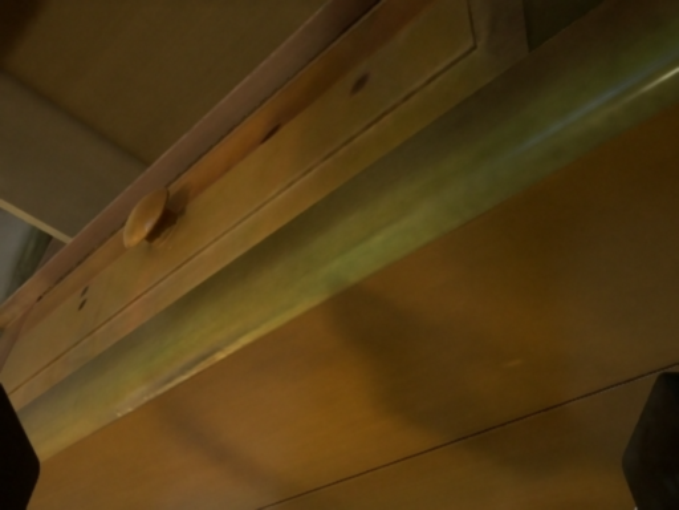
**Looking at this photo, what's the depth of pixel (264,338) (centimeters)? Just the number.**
17.9

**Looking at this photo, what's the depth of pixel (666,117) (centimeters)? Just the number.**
11.9

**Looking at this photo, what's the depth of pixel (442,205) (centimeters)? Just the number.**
14.2

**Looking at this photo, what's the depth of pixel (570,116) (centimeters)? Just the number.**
12.5

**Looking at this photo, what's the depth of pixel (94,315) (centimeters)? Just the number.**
43.6

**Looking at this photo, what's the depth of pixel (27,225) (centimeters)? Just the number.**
125.9

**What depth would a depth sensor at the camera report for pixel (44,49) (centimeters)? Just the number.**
65.7

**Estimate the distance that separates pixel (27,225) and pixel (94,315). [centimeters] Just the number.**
94.1

